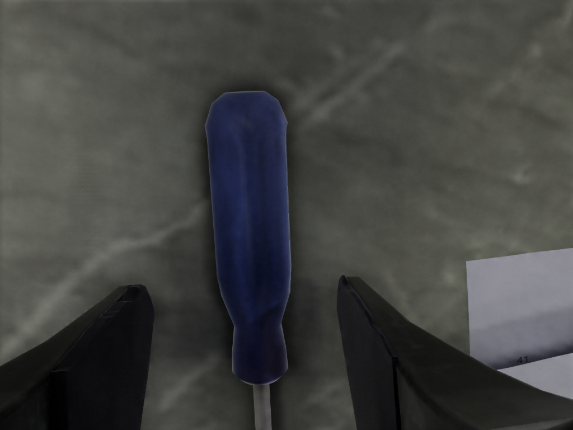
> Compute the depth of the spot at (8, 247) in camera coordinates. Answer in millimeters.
Somewhere near 170 millimeters.
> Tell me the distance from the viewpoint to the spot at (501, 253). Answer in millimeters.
I'd estimate 175 millimeters.
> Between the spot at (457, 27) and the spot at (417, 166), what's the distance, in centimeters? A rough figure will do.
About 4 centimeters, straight-line.
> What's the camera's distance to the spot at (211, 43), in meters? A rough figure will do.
0.16 meters or so.
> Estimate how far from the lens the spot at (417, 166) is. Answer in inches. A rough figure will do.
Around 7 inches.
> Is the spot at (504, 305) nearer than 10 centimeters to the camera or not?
nope
